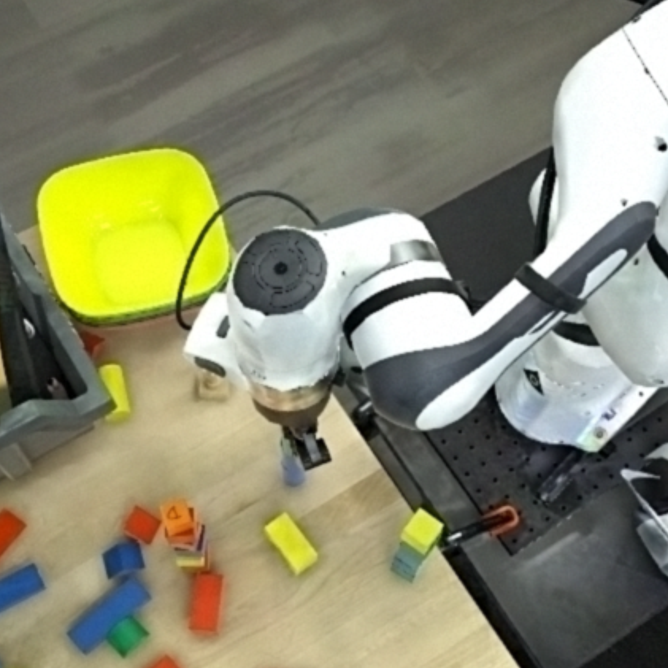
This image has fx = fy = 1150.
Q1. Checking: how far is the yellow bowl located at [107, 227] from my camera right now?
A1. Roughly 1.41 metres.

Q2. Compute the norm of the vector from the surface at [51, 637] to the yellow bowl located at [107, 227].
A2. Just about 0.48 metres.

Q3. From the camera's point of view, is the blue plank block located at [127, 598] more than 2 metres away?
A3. No

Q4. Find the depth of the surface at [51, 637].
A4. About 1.25 metres from the camera.

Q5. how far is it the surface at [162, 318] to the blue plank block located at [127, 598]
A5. Around 0.31 metres.

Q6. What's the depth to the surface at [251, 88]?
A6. About 2.62 metres.

